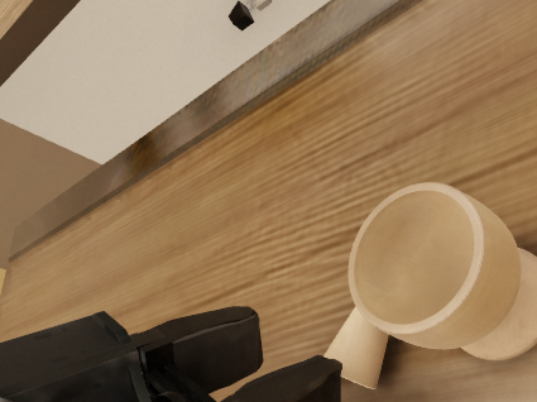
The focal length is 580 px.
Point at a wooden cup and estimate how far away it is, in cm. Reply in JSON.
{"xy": [415, 269], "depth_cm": 20.0}
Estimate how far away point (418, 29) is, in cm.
28.4
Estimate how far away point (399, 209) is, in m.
0.189
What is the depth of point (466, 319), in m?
0.162
